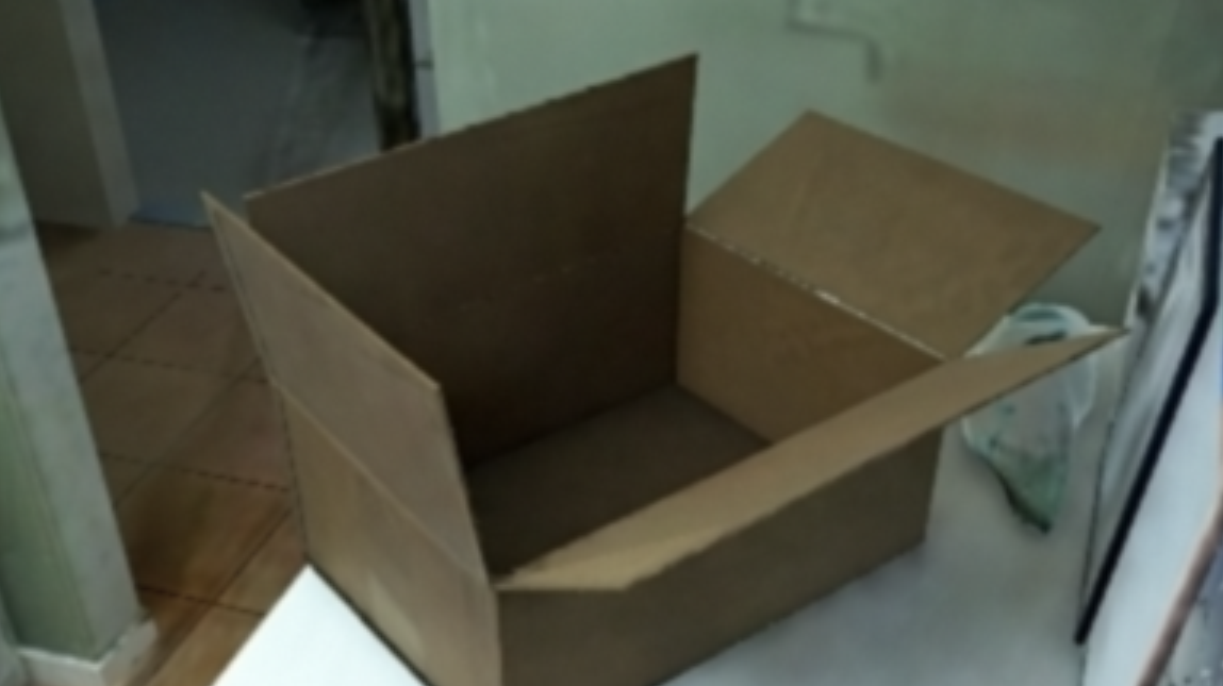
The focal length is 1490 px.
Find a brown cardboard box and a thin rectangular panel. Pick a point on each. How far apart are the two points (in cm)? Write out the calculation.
Brown cardboard box: pixel (653, 403), depth ≈ 137.0 cm
Thin rectangular panel: pixel (1167, 355), depth ≈ 101.6 cm
Offset in the image plane ≈ 31.4 cm
Depth offset = 137.0 - 101.6 = 35.4 cm
Total distance = √(offset in the image plane² + depth offset²) = √(31.4² + 35.4²) = 47.3 cm
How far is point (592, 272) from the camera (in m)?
1.26
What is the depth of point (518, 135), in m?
1.13
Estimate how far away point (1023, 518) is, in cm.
119.6
